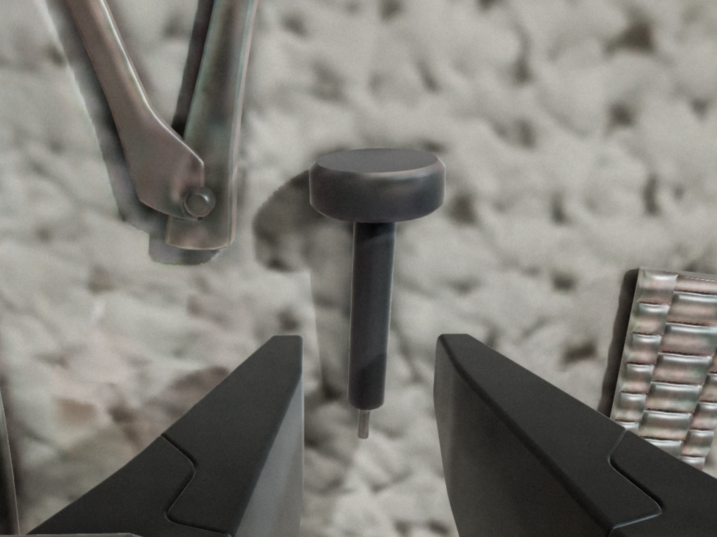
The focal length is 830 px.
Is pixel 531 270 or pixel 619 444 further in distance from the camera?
pixel 531 270

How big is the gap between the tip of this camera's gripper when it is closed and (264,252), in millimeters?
25

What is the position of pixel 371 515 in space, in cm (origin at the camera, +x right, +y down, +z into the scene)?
(0.2, 4.2, 14.0)

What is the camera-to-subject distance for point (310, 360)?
5.12 inches

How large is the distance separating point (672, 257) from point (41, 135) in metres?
0.10

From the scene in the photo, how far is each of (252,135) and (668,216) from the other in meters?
0.06

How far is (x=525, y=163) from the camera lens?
122 mm

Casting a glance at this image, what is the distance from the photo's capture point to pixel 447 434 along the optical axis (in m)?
0.10

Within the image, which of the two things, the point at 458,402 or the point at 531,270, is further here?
the point at 531,270

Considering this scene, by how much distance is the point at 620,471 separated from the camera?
70 millimetres

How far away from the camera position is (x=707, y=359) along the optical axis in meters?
0.13

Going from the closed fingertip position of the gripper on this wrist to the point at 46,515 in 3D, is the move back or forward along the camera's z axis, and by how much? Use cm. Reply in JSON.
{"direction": "forward", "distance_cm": 2.4}

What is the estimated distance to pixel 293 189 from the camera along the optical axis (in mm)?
121

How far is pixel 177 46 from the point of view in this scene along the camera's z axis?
0.11 m

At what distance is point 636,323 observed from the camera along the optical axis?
127 millimetres

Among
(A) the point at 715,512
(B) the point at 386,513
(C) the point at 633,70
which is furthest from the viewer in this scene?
(B) the point at 386,513

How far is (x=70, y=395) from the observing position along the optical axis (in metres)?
0.13

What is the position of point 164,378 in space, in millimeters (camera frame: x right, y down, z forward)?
(-30, 17, 130)

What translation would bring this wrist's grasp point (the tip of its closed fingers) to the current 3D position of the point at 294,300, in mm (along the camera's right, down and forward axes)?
(-11, -9, 14)

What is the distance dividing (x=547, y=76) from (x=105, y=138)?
63 mm

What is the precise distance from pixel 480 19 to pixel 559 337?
0.165 ft

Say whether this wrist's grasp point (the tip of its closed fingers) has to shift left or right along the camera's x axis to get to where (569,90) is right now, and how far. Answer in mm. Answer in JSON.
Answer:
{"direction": "right", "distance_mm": 28}

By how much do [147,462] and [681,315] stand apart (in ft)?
0.29

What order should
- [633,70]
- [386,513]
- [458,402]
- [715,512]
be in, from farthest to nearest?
[386,513], [633,70], [458,402], [715,512]

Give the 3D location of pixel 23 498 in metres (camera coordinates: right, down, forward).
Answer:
(-0.055, 0.038, 0.135)

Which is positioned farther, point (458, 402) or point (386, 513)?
point (386, 513)
